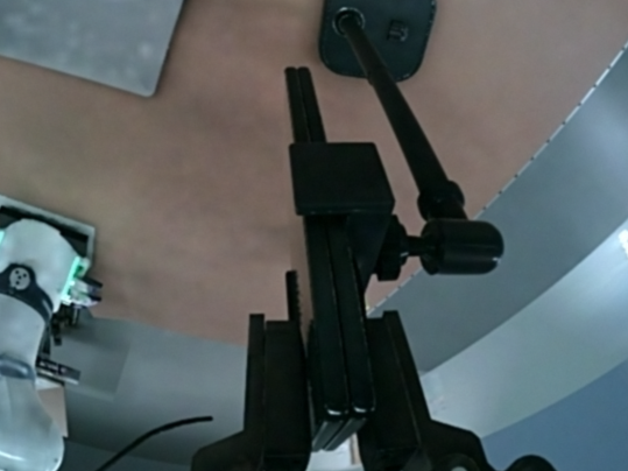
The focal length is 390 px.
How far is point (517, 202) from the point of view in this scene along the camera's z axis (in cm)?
165.5

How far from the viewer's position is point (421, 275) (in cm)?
199.3

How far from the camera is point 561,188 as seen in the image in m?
1.615

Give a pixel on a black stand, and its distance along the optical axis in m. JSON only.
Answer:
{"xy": [383, 40], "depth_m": 0.382}

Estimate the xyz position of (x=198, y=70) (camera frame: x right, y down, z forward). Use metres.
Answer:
(-0.131, -0.190, 0.406)

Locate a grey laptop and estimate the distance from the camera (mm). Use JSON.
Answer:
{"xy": [76, 14], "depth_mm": 315}

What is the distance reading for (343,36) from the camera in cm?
37.6

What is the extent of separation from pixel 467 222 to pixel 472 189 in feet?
1.557

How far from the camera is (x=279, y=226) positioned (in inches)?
23.90

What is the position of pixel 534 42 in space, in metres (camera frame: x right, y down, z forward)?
(0.291, -0.240, 0.404)

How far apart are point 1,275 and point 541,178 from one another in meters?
1.897

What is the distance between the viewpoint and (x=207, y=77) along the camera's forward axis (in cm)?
41.5

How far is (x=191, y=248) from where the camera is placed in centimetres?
63.0

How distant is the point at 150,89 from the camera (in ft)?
1.315

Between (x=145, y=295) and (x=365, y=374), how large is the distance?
733 millimetres

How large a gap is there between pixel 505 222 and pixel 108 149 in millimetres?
1764

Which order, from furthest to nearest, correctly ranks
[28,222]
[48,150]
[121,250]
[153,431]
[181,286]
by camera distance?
[181,286] → [121,250] → [28,222] → [48,150] → [153,431]

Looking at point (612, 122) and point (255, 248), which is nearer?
point (255, 248)

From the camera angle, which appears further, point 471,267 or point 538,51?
point 538,51
